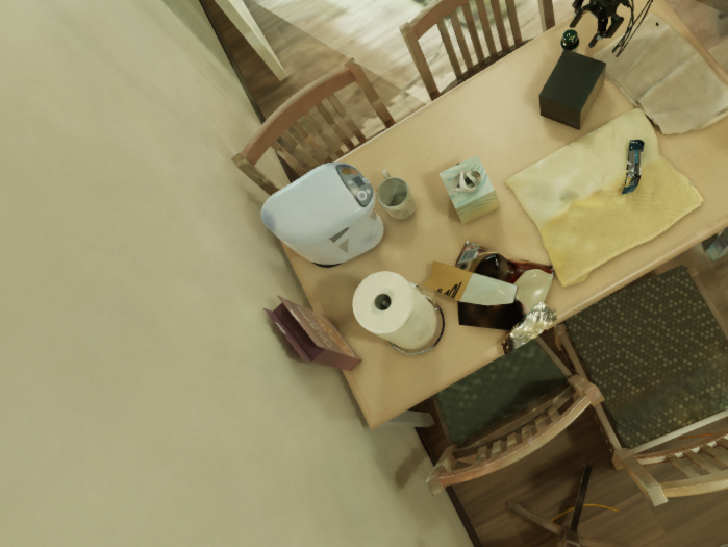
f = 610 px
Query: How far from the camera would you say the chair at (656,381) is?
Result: About 1.73 meters
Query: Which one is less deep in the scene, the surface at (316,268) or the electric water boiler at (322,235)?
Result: The electric water boiler at (322,235)
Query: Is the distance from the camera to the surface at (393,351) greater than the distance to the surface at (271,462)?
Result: Yes
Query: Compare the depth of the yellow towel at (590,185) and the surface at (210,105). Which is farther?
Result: The surface at (210,105)
